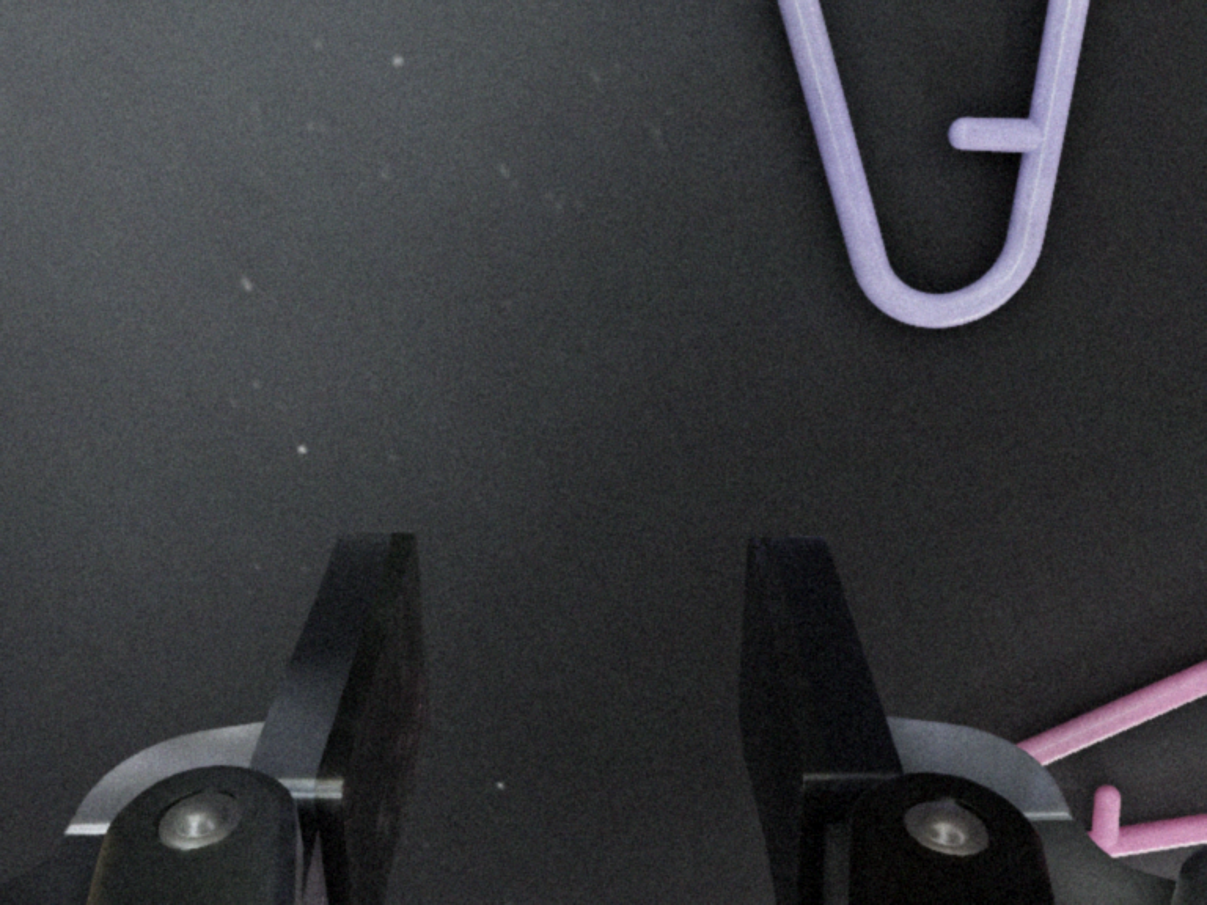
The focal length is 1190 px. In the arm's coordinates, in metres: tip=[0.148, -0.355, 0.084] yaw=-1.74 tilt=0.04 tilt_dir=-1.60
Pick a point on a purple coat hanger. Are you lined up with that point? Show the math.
Purple coat hanger: pixel (802, 14)
Going straight down, the gripper lands at: (571, 270)
Offset right in the image: about 0.042 m
Offset up in the image: about 0.048 m
Image right, in the arm's axes = (cos(yaw), sin(yaw)) = (cos(-1.74), sin(-1.74)) = (-0.168, -0.986)
Image up, in the arm's axes = (-sin(yaw), cos(yaw)) = (0.986, -0.168)
Move = offset right * image right + offset up * image up = 0.042 * (-0.168, -0.986) + 0.048 * (0.986, -0.168) = (0.040, -0.049) m
New position = tip + move = (0.148, -0.355) + (0.040, -0.049) = (0.188, -0.404) m
Length of the move = sqrt(0.040^2 + (-0.049)^2) = 0.063 m
Lined up (within 0.02 m)? 0.063 >= 0.02, so no
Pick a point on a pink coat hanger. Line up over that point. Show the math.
Pink coat hanger: pixel (1047, 748)
Going straight down, the gripper lands at: (571, 270)
Offset right in the image: about 0.111 m
Offset up in the image: about -0.117 m
Image right, in the arm's axes = (cos(yaw), sin(yaw)) = (cos(-1.74), sin(-1.74)) = (-0.168, -0.986)
Image up, in the arm's axes = (-sin(yaw), cos(yaw)) = (0.986, -0.168)
Move = offset right * image right + offset up * image up = 0.111 * (-0.168, -0.986) + (-0.117) * (0.986, -0.168) = (-0.134, -0.090) m
New position = tip + move = (0.148, -0.355) + (-0.134, -0.090) = (0.014, -0.445) m
Length of the move = sqrt((-0.134)^2 + (-0.090)^2) = 0.161 m
Already lined up (within 0.02 m)? 0.161 >= 0.02, so no
